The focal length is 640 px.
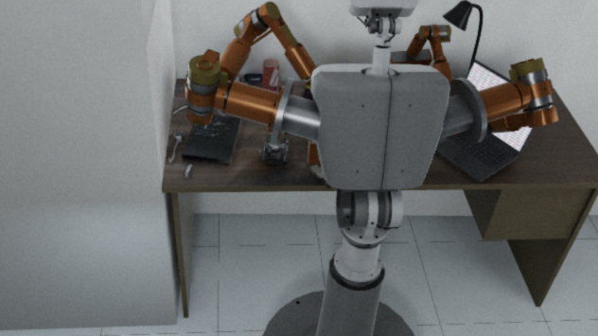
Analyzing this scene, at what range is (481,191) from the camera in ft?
7.923

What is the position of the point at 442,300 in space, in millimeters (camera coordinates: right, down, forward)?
(605, 559, 2688)

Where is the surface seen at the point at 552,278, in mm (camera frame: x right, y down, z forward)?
(1020, 446, 2570)

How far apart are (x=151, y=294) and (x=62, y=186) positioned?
59.8cm

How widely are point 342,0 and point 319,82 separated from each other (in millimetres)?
967

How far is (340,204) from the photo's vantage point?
162.7cm

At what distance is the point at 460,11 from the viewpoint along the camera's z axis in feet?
7.064

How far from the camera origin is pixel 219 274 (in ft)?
8.925

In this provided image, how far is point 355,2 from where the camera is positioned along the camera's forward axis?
144.2 centimetres

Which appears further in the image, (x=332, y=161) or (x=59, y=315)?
(x=59, y=315)

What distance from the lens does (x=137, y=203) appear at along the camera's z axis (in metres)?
2.063

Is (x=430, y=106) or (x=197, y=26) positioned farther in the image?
(x=197, y=26)

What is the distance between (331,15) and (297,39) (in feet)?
0.514

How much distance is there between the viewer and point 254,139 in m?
2.235

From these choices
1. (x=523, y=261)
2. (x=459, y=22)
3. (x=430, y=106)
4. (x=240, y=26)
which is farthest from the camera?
(x=523, y=261)

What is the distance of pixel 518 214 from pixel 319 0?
3.468 ft

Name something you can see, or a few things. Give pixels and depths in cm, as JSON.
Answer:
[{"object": "black desk lamp", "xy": [464, 8], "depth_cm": 215.0}, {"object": "red cylindrical container", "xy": [271, 80], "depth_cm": 240.2}, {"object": "flat black box", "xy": [223, 146], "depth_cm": 214.5}]

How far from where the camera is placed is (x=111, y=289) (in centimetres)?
233.7
